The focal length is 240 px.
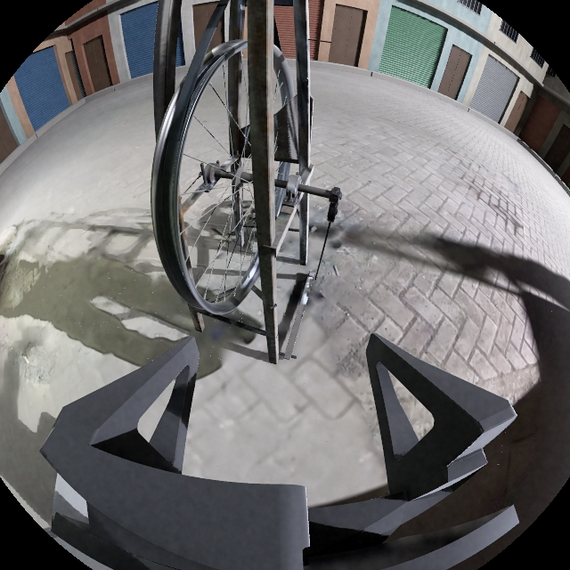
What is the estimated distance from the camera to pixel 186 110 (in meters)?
0.202

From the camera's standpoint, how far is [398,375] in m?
0.082

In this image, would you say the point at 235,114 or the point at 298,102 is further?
the point at 235,114

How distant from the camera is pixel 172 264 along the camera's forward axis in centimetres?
30.8

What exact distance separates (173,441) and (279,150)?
0.659 meters

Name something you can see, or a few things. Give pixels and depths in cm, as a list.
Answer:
- pedal-powered wheeled machine (277, 130): 52.2 cm

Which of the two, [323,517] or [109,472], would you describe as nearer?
[109,472]

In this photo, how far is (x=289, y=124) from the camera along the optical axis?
1.642ft

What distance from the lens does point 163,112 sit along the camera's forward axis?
26.6 cm

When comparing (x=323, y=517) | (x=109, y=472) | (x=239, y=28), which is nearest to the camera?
(x=109, y=472)

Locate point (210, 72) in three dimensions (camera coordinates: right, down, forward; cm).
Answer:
(-8.8, -25.1, 19.0)

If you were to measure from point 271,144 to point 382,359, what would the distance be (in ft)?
0.997

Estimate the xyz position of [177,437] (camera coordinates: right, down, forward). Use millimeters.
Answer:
(-47, 67, 82)

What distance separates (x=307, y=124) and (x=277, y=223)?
0.906 ft

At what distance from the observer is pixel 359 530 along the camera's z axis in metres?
0.047

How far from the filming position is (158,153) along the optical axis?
0.218 meters

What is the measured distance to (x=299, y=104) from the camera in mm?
434

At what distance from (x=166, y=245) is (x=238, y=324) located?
1.314 feet
